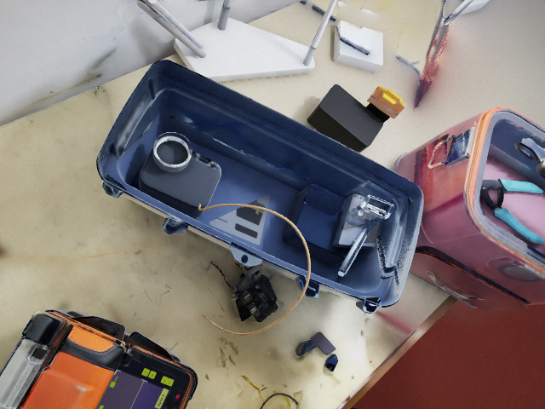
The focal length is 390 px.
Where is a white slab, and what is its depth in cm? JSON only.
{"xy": [234, 50], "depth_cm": 63.8}
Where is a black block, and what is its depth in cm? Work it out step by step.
Pixel: (347, 115)
Edge pixels: (330, 89), (379, 131)
Size in the image = √((379 - 330)² + (131 - 89)²) = 65 px
Actual size ≈ 10.6 cm
Distance from the camera = focal length · actual size / size in the image = 390 · 10.6 / 65 = 63.6 cm
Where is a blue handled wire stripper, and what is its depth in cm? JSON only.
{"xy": [517, 227], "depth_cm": 55.8}
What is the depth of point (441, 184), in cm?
52.0
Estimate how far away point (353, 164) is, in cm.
53.3
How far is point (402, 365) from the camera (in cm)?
139.0
